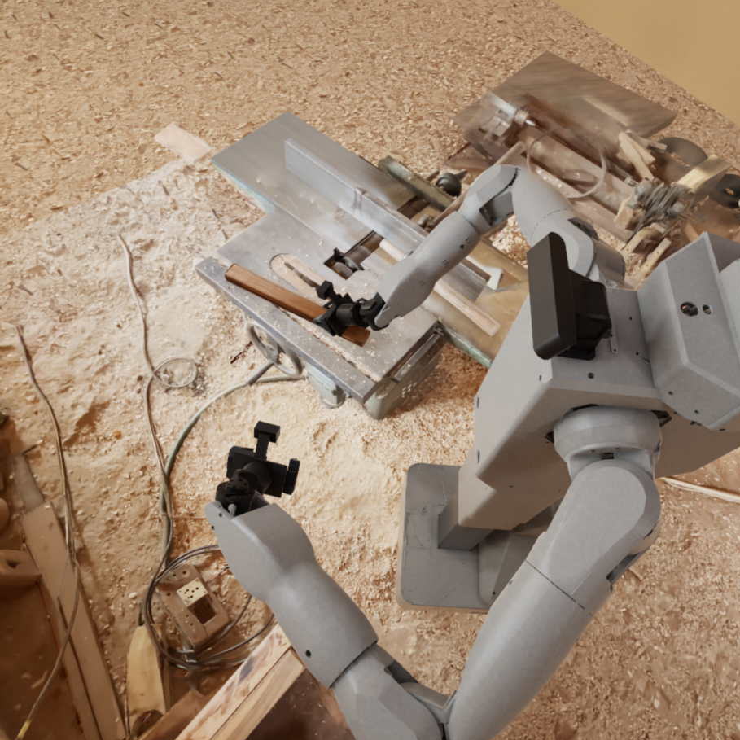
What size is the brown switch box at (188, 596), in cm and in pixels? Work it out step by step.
True size ≈ 27.4 cm
Opposite edges: (172, 570), (214, 635)
Size in pixels = √((214 - 172)² + (635 - 570)²) = 77 px
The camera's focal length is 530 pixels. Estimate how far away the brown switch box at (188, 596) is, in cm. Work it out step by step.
Distance = focal length · true size / size in pixels = 530 · 27.4 / 77 = 188.6 cm
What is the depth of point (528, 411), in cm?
78.6
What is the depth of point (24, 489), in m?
2.029
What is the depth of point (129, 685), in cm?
173.3
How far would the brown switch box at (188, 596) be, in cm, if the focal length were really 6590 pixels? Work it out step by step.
Distance = focal length · true size / size in pixels = 6590 · 27.4 / 77 = 2345.0 cm
